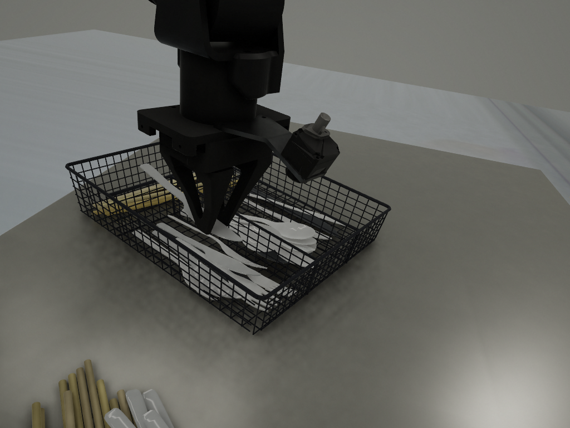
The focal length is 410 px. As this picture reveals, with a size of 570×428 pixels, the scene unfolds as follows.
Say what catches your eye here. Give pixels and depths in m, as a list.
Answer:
- white knife (171, 186): 0.406 m
- tan chopstick (78, 419): 0.286 m

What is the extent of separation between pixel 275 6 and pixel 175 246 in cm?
28.8

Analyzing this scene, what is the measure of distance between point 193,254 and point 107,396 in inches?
5.24

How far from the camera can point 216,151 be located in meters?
0.280

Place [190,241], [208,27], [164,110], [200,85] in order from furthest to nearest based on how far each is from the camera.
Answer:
1. [190,241]
2. [164,110]
3. [200,85]
4. [208,27]

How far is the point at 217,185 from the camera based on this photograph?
299 mm

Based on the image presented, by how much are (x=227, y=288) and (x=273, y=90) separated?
0.202 m

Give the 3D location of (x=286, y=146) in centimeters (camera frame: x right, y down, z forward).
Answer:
(0.1, -4.3, 25.9)

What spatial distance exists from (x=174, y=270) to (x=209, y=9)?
0.860ft

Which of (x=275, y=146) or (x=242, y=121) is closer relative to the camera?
(x=275, y=146)

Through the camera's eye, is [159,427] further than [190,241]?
No

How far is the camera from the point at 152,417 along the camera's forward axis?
29.1 centimetres

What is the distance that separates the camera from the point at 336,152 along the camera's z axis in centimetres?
25.6

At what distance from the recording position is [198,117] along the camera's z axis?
0.287m

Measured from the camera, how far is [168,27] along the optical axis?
0.264 metres

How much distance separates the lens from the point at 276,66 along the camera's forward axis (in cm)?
29.8

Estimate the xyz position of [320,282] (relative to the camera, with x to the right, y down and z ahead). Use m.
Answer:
(0.039, 0.076, 0.452)

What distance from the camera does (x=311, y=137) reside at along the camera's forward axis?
0.255 m
